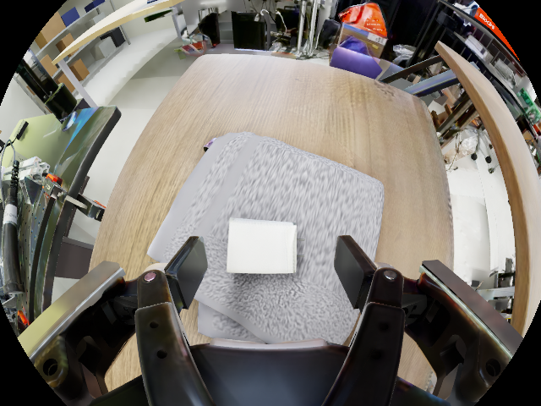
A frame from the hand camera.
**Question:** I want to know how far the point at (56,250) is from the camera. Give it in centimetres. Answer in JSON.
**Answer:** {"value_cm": 17.0}

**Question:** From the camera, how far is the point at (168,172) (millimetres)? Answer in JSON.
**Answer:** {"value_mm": 204}

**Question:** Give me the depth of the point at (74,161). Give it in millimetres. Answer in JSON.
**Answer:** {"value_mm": 207}

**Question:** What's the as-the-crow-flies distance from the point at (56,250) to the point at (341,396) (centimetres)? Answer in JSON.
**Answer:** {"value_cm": 37.9}

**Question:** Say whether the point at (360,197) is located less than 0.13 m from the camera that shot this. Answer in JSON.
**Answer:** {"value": false}

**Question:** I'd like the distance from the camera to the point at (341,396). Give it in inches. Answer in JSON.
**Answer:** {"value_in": 0.8}

